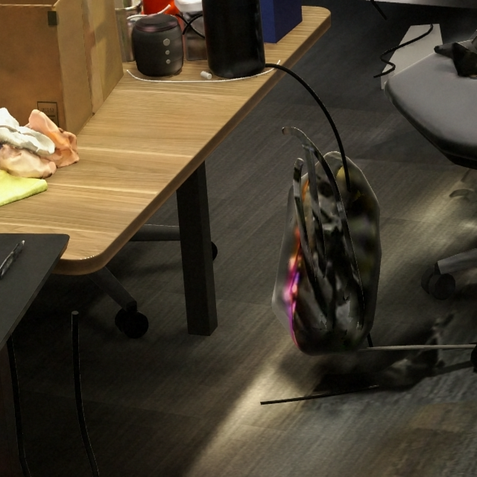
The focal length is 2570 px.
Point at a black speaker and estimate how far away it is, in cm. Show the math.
Pixel: (228, 35)
Edge pixels: (205, 40), (263, 35)
Size in the image = √((263 − 205)² + (40 − 35)²) = 58 px
True size ≈ 10.6 cm
Depth = focal length × true size / size in the image = 2570 × 10.6 / 58 = 469.7 cm
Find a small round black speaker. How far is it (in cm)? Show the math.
Pixel: (151, 32)
Edge pixels: (155, 13), (161, 76)
Size in the image = √((161 − 155)² + (76 − 13)²) = 63 px
True size ≈ 12.1 cm
Depth = focal length × true size / size in the image = 2570 × 12.1 / 63 = 493.6 cm
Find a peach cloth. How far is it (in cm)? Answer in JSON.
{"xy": [25, 165], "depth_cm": 436.1}
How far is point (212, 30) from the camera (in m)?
4.738
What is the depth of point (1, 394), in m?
4.403
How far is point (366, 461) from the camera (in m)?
4.793
